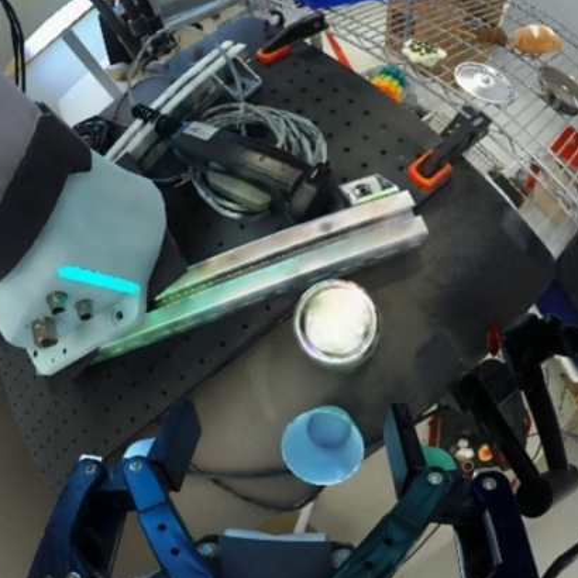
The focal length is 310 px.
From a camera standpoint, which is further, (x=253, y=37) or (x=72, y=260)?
(x=253, y=37)

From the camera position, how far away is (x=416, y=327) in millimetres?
249

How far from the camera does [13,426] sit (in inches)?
12.34

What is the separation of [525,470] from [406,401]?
4.60 inches

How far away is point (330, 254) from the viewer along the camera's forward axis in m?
0.221

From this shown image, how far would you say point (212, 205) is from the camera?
0.286 metres

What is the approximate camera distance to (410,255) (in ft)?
0.861

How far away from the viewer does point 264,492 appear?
0.242 meters

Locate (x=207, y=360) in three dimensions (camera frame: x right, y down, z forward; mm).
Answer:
(-72, 62, 265)

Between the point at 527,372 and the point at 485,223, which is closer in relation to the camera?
the point at 527,372

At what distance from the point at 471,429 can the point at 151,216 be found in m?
0.894

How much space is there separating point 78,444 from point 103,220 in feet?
0.863

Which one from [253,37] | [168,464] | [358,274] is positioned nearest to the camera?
[168,464]

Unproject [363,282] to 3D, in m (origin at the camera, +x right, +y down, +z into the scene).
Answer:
(0.064, -0.006, 0.266)

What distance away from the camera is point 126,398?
272 mm

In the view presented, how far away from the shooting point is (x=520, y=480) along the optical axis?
0.437 feet

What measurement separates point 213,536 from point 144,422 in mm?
234
